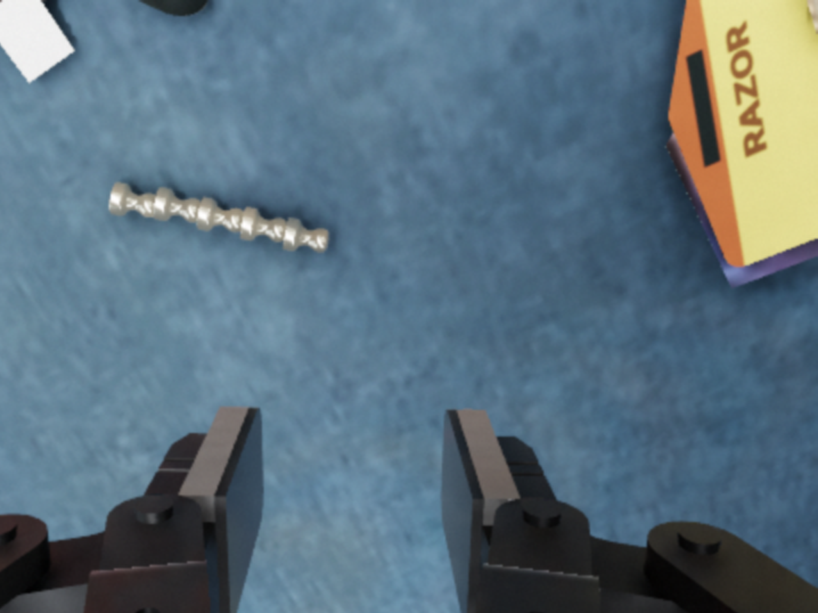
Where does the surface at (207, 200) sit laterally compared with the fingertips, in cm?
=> 5.5 centimeters to the left
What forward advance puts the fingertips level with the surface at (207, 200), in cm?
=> 18.5 centimeters
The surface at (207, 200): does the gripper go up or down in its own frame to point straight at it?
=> up
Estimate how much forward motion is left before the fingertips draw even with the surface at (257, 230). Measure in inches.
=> 7.2 inches
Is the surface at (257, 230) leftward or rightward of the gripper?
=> left
